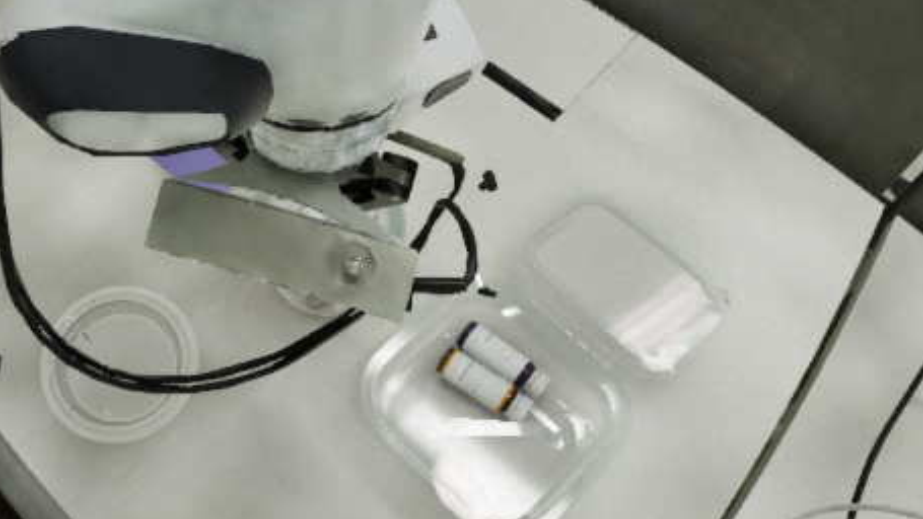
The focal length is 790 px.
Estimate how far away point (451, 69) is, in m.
0.385
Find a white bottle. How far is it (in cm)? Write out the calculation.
Pixel: (506, 392)
Edge pixels: (442, 357), (510, 403)
Apparent size = sqrt((510 - 442)^2 + (403 - 357)^2) = 82 px
Real size ≈ 6.3 cm
Distance = focal length * real size / apparent size = 790 * 6.3 / 82 = 60.7 cm
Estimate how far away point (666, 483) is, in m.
0.576
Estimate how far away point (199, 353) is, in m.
0.602
